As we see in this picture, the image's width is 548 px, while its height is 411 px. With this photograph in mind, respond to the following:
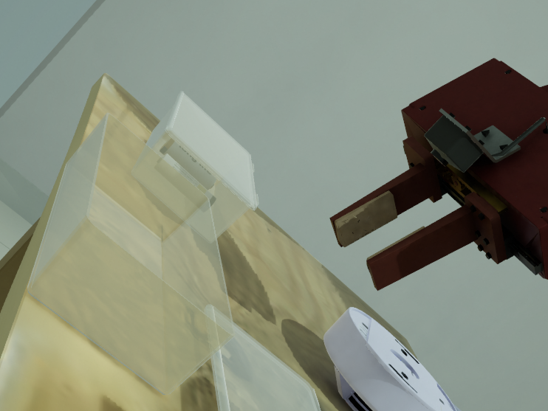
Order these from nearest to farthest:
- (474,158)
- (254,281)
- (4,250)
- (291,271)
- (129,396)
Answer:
(129,396) → (474,158) → (254,281) → (291,271) → (4,250)

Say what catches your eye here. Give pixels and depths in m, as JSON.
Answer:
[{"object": "clear plastic box", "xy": [133, 263], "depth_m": 0.345}]

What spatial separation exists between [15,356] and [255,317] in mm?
267

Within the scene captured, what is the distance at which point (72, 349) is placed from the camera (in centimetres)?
34.1

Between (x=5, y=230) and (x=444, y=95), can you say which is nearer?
(x=444, y=95)

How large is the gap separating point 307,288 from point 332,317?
3.3cm

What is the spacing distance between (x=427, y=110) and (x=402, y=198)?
0.062 m

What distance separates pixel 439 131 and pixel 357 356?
0.459 feet

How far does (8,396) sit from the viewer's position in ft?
0.927

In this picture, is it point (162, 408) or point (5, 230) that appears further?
point (5, 230)

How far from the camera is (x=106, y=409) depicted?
1.066 feet

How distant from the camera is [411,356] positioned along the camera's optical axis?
0.612 meters

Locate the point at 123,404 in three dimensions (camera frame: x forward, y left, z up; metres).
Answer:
(0.338, 0.055, -0.073)

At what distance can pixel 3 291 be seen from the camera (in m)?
0.786

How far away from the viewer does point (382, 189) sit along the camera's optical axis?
555 millimetres

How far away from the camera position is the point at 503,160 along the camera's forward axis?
530 millimetres

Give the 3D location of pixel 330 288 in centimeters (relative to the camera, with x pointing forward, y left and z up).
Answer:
(82.4, -5.1, -7.5)

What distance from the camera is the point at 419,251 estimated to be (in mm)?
524
